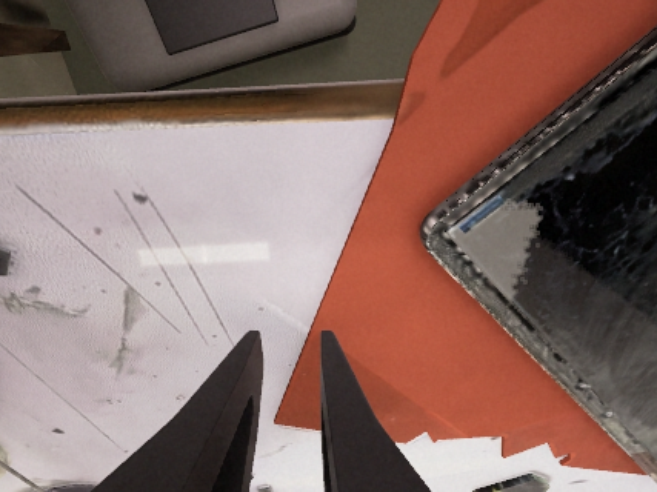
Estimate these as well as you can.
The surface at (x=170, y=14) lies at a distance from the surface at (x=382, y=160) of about 61.4 centimeters.
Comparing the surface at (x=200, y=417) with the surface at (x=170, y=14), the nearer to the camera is the surface at (x=200, y=417).
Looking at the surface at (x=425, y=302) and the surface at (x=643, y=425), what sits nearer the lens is the surface at (x=425, y=302).
